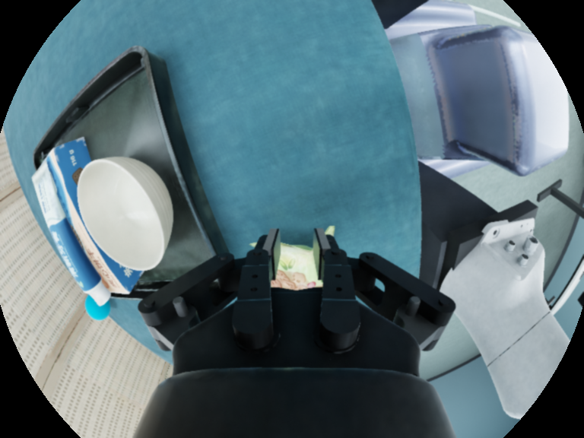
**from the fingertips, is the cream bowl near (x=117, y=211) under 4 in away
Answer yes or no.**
No

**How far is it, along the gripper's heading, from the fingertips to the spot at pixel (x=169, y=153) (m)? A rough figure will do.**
0.01 m

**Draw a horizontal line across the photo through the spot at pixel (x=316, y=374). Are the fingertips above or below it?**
Above

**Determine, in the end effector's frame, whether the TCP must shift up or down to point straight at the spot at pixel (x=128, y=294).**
Down

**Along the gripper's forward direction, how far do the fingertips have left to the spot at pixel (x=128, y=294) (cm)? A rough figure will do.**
6 cm

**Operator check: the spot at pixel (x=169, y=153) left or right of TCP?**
Left

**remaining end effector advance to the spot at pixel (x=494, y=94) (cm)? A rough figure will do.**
5 cm

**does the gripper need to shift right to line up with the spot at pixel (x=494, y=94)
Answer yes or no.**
Yes

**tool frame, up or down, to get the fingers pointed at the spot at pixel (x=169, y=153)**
Up

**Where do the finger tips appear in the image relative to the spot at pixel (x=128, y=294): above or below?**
Above

